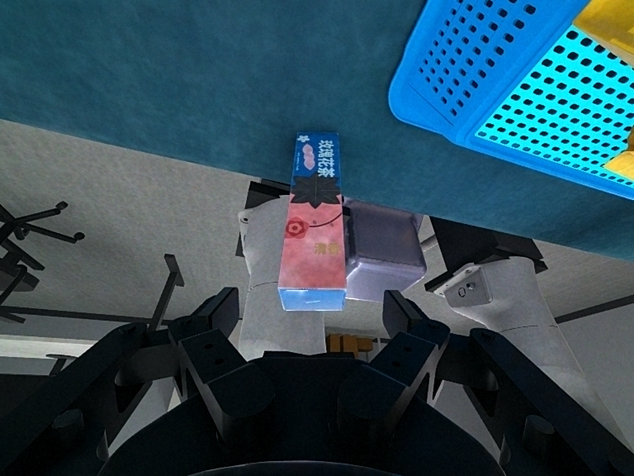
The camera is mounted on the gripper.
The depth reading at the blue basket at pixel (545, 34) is 148 millimeters.
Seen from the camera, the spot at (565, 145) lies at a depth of 209 millimeters.
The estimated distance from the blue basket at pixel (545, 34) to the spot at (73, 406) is 272 millimeters.
